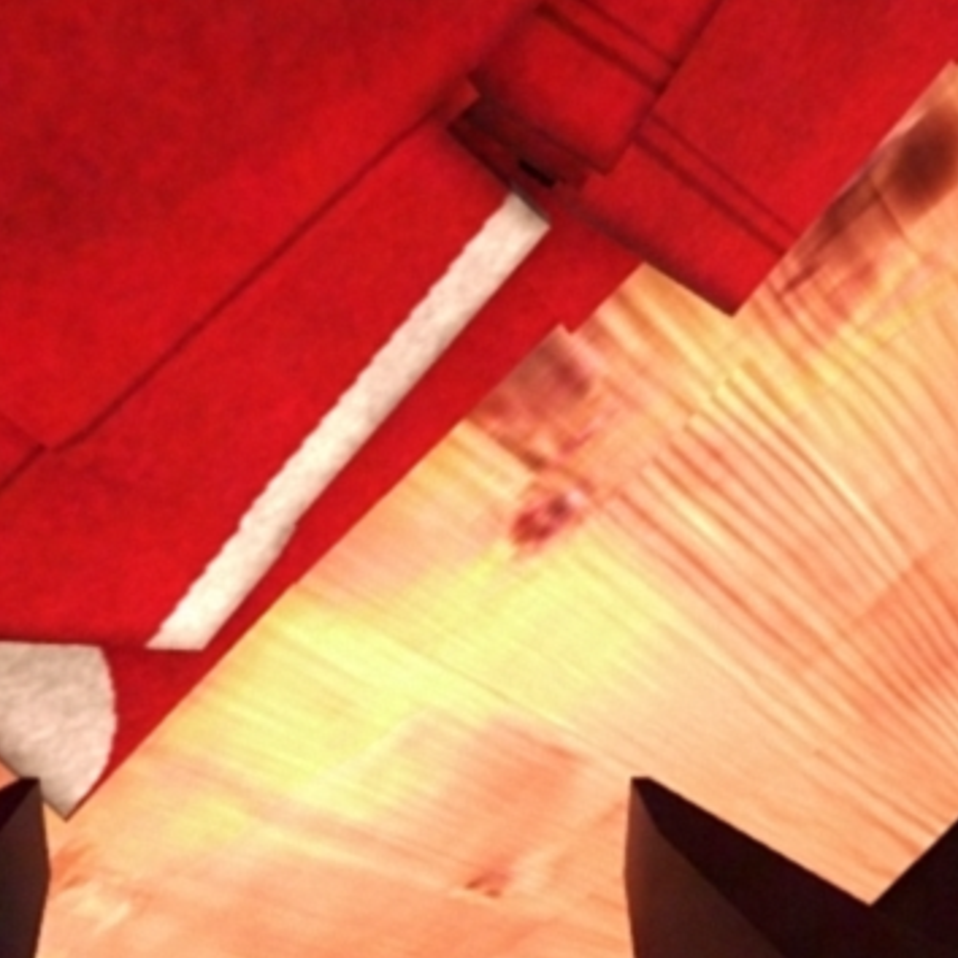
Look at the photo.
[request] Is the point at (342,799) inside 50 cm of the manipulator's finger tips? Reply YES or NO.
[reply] YES
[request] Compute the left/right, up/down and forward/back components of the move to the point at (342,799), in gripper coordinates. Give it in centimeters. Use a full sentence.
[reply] Measured from the fingertips in the gripper's frame, the point at (342,799) lies 0.7 cm to the left, 14.5 cm down and 20.5 cm forward.
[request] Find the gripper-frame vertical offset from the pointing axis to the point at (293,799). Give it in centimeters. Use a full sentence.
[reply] The up/down move of the end effector in its own frame that lines it up with the point at (293,799) is 13.8 cm down.
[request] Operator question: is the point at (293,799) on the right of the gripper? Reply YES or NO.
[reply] NO
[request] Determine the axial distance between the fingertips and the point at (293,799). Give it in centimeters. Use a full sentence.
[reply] The approach depth from the fingertips to the point at (293,799) is about 19.6 cm.
